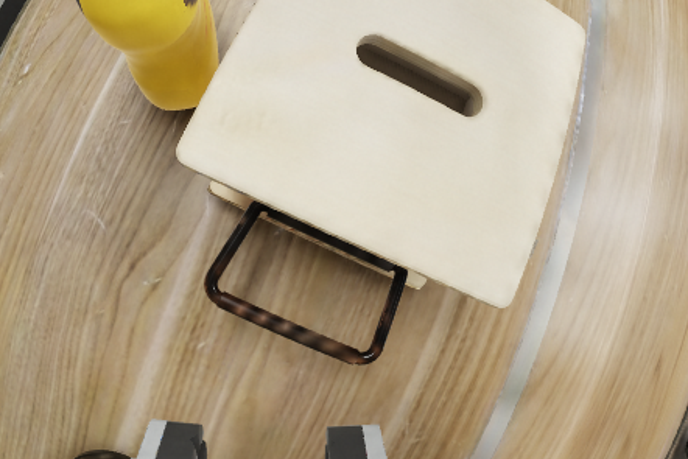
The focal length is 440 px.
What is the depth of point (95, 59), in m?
0.290
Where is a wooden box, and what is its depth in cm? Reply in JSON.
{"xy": [483, 185], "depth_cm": 16.6}
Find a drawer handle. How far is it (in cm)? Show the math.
Location: (282, 329)
Opposite edges: (222, 247), (391, 324)
Size in the image = √((391 - 222)² + (324 - 247)²) = 186 px
Physical size ≈ 9.5 cm
Depth = focal length · physical size / size in the image = 440 · 9.5 / 186 = 22.5 cm
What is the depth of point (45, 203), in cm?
27.8
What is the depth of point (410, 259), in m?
0.162
